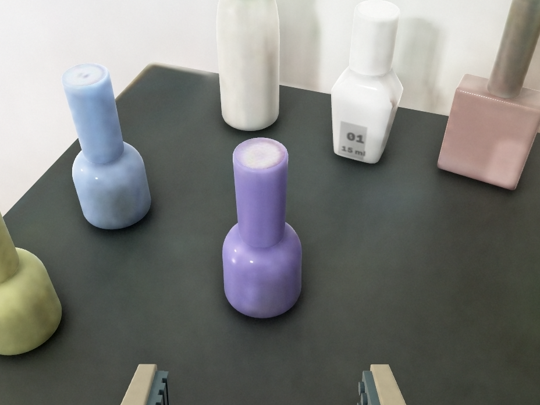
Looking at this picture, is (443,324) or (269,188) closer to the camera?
(269,188)

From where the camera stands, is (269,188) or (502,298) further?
(502,298)

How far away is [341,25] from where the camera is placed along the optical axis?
320 mm

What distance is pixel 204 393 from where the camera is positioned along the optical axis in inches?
8.02

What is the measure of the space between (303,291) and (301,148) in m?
0.091

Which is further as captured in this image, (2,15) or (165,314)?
(2,15)

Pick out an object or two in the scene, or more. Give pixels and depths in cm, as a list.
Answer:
- pale green bottle (17, 305): 19.9 cm
- purple bottle (251, 288): 21.3 cm
- light blue bottle (109, 188): 24.2 cm
- white bottle (252, 91): 29.2 cm
- pink square bottle (497, 158): 26.9 cm

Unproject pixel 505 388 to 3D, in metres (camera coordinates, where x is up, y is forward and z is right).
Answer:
(-0.064, 0.205, 0.081)

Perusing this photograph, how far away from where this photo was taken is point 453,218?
26.5 cm

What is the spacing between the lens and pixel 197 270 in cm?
24.3

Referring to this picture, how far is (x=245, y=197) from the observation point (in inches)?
7.56

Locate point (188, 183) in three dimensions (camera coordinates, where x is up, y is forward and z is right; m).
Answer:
(0.009, 0.282, -0.039)

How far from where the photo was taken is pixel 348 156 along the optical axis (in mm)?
293

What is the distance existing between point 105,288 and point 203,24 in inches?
7.09

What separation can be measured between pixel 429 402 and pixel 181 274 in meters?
0.105

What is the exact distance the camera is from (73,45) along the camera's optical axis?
1.287 feet

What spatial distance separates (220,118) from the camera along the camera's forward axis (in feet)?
1.052

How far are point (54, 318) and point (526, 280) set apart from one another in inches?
7.22
